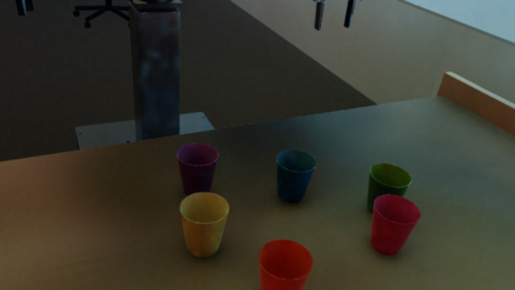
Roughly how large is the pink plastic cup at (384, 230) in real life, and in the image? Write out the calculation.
Real span: about 10.2 cm
Edges: (374, 248), (403, 198)
Apparent span = sqrt((403 - 374)^2 + (248 - 198)^2) = 58 px
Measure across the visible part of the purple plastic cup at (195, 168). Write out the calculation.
Real span: about 7.0 cm
Edges: (179, 171), (216, 165)
Apparent span = sqrt((216 - 179)^2 + (171 - 165)^2) = 37 px
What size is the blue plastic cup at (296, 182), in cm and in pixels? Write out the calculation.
Real span: about 10.4 cm
Edges: (296, 149), (296, 202)
Apparent span = 202 - 149 = 53 px
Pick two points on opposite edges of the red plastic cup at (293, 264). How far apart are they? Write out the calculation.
Real span: about 7.8 cm
Edges: (259, 264), (313, 264)
Apparent span = 313 - 259 = 54 px
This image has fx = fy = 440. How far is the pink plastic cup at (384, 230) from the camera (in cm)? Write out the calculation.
Distance = focal length * real span / apparent span = 440 * 10.2 / 58 = 77.4 cm
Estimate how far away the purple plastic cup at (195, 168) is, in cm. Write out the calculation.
Distance = focal length * real span / apparent span = 440 * 7.0 / 37 = 83.2 cm
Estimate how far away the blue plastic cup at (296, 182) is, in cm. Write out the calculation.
Distance = focal length * real span / apparent span = 440 * 10.4 / 53 = 86.3 cm
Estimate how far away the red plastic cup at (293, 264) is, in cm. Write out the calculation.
Distance = focal length * real span / apparent span = 440 * 7.8 / 54 = 63.6 cm
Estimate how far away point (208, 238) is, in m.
0.69
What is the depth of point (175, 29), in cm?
143.2
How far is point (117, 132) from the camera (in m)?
1.82
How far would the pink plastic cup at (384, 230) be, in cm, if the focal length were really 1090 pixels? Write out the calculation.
Distance = focal length * real span / apparent span = 1090 * 10.2 / 58 = 191.7 cm
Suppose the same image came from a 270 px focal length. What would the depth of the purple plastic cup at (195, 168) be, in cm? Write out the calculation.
Distance = focal length * real span / apparent span = 270 * 7.0 / 37 = 51.1 cm
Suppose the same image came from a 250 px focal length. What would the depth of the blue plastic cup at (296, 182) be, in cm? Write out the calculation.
Distance = focal length * real span / apparent span = 250 * 10.4 / 53 = 49.1 cm
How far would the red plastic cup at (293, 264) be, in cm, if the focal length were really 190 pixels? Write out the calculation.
Distance = focal length * real span / apparent span = 190 * 7.8 / 54 = 27.4 cm
